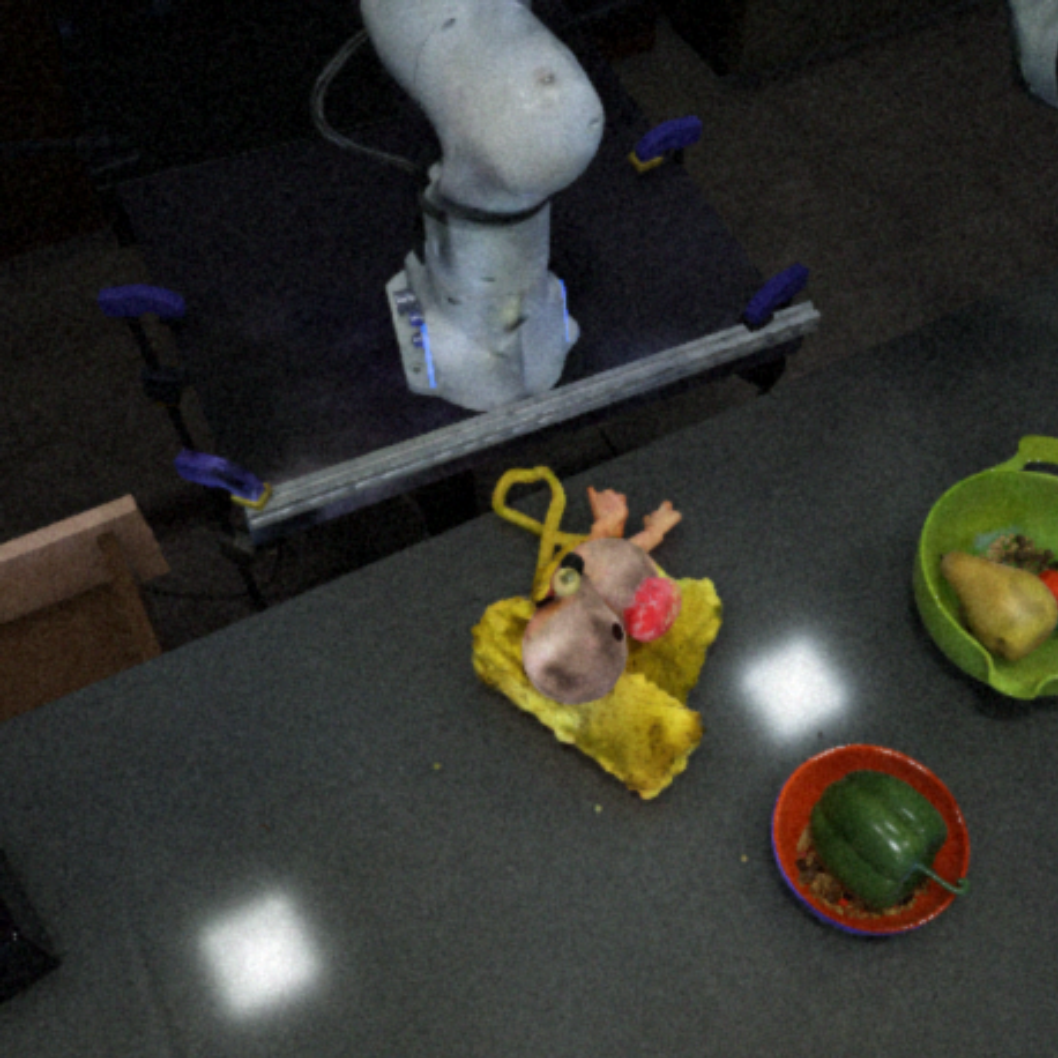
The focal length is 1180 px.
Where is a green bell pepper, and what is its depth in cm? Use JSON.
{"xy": [897, 828], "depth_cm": 77.6}
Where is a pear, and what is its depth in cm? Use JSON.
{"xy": [1019, 627], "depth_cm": 89.6}
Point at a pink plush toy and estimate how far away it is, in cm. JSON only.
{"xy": [580, 592], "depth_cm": 82.7}
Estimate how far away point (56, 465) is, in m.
2.159
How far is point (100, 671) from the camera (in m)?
1.075
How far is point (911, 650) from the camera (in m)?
0.955
